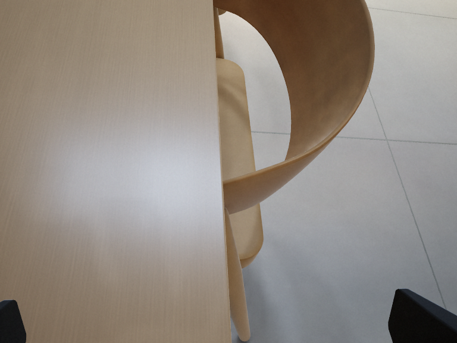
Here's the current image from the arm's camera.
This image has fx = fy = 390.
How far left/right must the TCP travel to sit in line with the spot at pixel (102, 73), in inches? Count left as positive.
3.7
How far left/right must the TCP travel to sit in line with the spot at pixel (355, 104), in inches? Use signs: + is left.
-5.8
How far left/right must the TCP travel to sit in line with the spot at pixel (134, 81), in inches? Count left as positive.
2.6
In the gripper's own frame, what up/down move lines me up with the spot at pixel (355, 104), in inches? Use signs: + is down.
1.2
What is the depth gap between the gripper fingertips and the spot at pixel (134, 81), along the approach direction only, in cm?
27.0
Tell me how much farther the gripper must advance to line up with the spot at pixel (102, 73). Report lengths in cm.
27.3
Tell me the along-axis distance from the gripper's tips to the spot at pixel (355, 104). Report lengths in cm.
30.5
